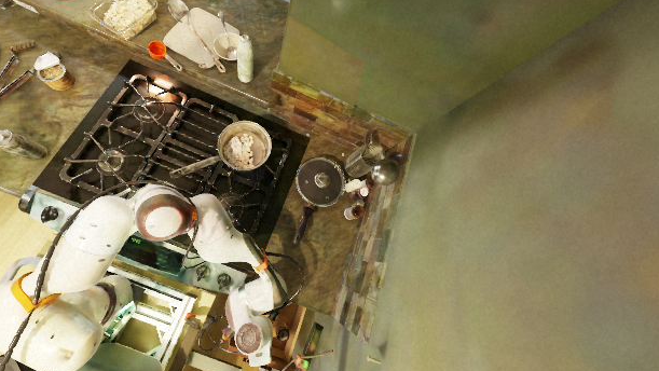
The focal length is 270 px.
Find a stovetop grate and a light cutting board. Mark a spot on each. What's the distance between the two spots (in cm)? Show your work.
Stovetop grate: pixel (67, 178), depth ≈ 89.8 cm
Light cutting board: pixel (183, 37), depth ≈ 97.6 cm
Gap across the image ≈ 60.9 cm
Depth gap = 97.6 - 89.8 = 7.8 cm
Distance = √(gap across the image² + depth gap²) = √(60.9² + 7.8²) = 61.4 cm
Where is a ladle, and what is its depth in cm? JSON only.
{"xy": [389, 168], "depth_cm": 84.8}
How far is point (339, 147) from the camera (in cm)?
117.1
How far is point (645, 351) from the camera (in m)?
0.26
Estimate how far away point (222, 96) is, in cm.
113.3
